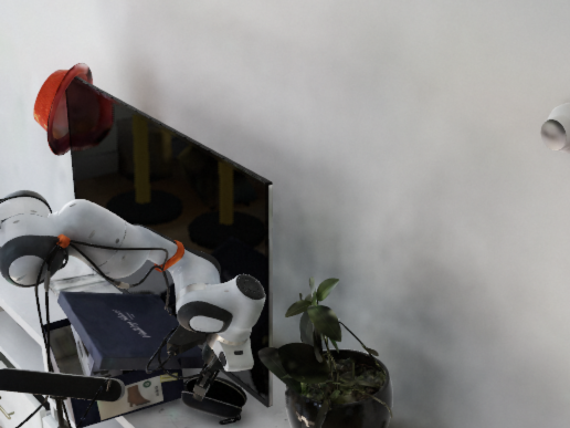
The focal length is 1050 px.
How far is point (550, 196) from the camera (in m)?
1.96
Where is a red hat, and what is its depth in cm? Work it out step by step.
Position in the image: (52, 100)
Opposite edges: (47, 140), (72, 66)
Span in pixels = √((72 − 47)² + (140 − 66)²) = 78 px
Physical span ≈ 21.0 cm
Depth = focal length × physical span / span in pixels = 1050 × 21.0 / 78 = 282.7 cm
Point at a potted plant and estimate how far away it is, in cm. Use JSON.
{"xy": [346, 389], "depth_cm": 225.5}
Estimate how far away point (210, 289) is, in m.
2.16
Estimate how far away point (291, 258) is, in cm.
268.5
